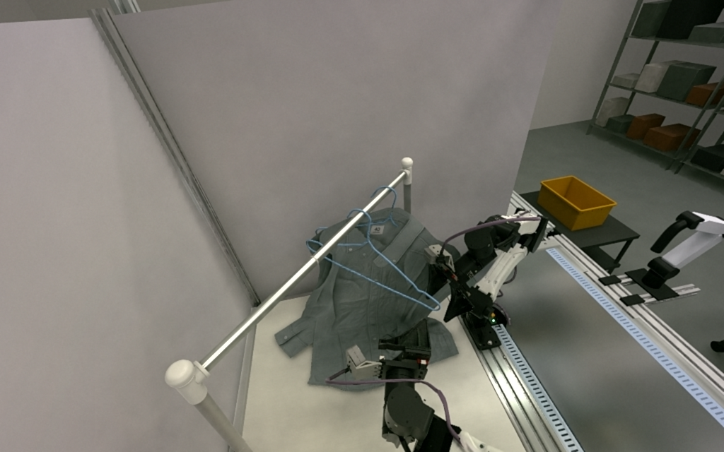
### I'm wondering how far the silver clothes rack seen at (x=187, y=383) is from the yellow crate seen at (x=568, y=207). Reply in plain English.
~2049 mm

### How far is the silver clothes rack seen at (x=187, y=383) from me, looking through this camera? Reply in plain English.
About 353 mm from the camera.

### How far from the camera would you say point (x=537, y=196) is? Reply in plain English.
About 2089 mm.

### Depth to the yellow crate seen at (x=568, y=207), please. Reply in plain English.
That's 1748 mm.

